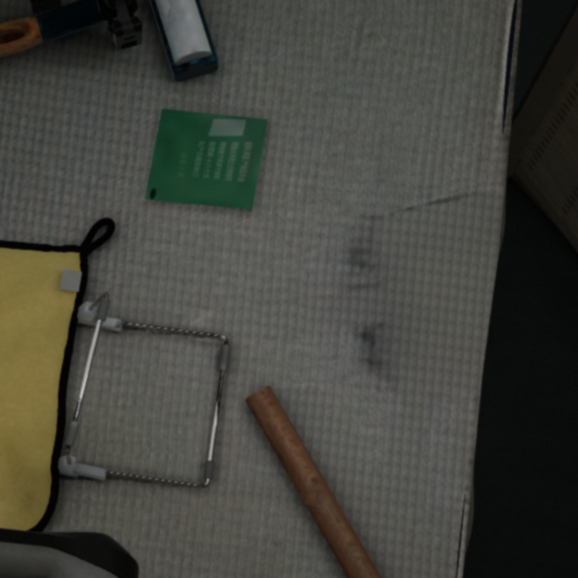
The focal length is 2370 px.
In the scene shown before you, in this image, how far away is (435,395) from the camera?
215.0 centimetres

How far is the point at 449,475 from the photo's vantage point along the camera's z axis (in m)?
2.133

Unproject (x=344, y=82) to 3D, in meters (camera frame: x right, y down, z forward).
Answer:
(0.052, -0.193, 2.222)

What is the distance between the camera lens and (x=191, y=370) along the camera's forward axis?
2148 millimetres

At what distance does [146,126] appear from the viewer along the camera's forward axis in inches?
86.80

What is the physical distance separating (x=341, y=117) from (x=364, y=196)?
0.261 ft

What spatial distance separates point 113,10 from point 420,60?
0.981 feet

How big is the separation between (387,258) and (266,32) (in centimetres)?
24.5

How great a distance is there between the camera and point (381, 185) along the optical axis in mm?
2198

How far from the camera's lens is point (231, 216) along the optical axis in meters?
2.186

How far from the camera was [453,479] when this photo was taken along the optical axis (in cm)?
213.3

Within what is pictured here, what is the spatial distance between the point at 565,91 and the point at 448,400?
2.021 ft

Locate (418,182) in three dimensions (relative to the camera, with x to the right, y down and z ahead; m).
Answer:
(0.120, -0.098, 2.200)

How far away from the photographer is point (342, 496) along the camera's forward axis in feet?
6.969
